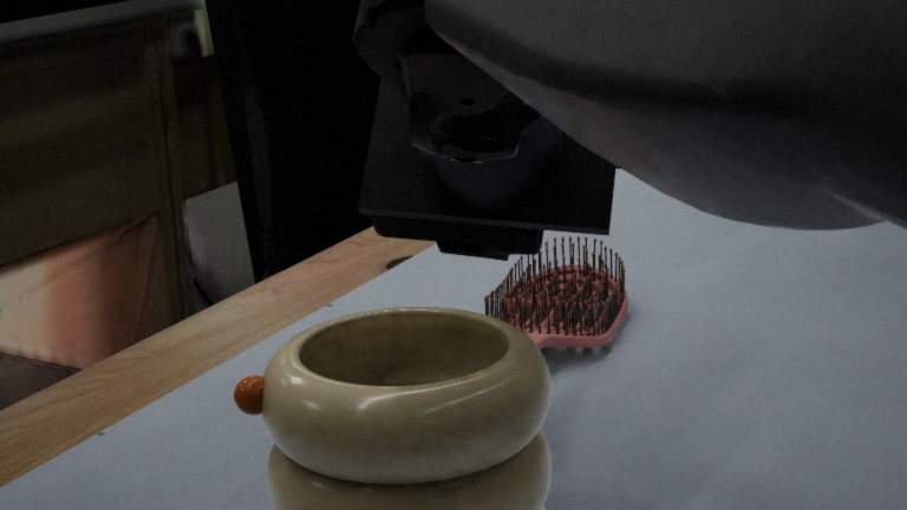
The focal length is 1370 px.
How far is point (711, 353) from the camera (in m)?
0.734
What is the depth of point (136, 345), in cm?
83.7
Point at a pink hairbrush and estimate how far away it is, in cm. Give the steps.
Location: (565, 292)
Opposite edges: (491, 292), (625, 292)
Size in the image = 625 − 491 = 134 px
True size ≈ 7.8 cm
Depth = focal length × true size ÷ size in the image = 1370 × 7.8 ÷ 134 = 79.7 cm
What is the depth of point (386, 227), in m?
0.572
